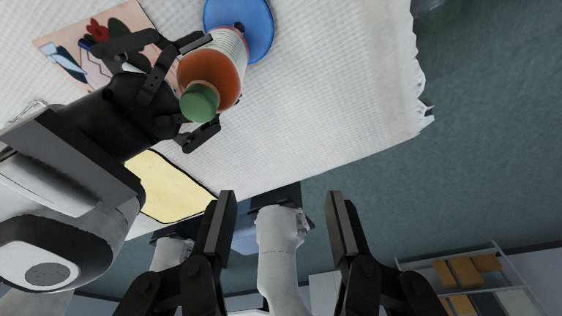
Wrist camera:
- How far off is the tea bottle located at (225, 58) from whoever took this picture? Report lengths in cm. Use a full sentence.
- Judging by eye, the tea bottle located at (225, 58) is 19.6 cm from the camera.
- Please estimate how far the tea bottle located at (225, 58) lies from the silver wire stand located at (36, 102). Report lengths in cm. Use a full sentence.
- The real-world distance between the tea bottle located at (225, 58) and the silver wire stand located at (36, 102) is approximately 45.7 cm.
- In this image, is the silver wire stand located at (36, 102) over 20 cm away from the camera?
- Yes.
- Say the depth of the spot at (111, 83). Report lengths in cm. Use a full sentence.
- From where the picture was taken, the spot at (111, 83) is about 19.7 cm away.
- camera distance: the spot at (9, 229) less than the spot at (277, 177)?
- Yes.
